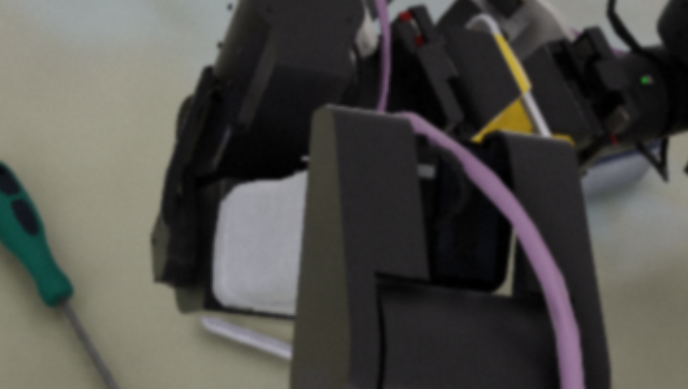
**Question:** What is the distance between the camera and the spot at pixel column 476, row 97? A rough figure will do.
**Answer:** 97 centimeters

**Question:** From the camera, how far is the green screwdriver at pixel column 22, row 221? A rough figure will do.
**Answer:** 110 centimeters

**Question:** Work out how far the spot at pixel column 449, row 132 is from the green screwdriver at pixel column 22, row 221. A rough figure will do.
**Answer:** 29 centimeters

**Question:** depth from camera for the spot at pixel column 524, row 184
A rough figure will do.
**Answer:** 66 centimeters

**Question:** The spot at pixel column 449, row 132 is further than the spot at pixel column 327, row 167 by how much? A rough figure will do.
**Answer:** 31 centimeters

